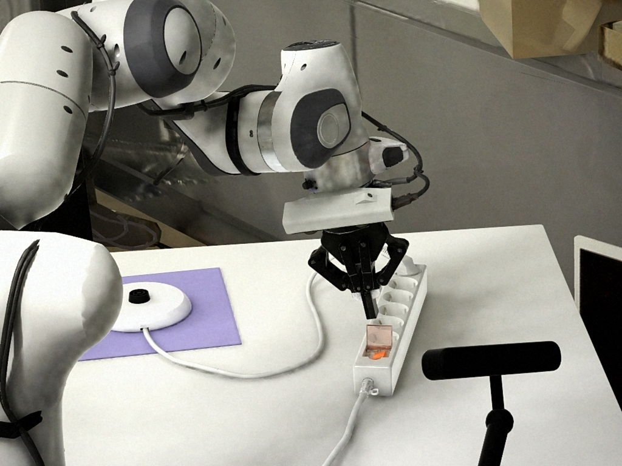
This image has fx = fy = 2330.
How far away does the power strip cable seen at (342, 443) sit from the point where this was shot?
around 2.72m
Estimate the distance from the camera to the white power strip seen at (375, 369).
around 2.84m
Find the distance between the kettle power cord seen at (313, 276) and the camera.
around 3.17m
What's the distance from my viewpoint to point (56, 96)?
around 2.22m
